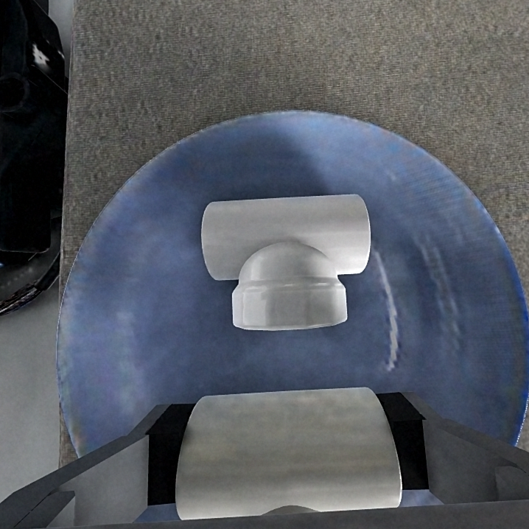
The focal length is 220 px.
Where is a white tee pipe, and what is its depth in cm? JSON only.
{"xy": [276, 287], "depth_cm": 7.3}
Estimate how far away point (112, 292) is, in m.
0.10
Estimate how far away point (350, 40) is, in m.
0.13
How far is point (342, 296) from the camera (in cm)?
8.5
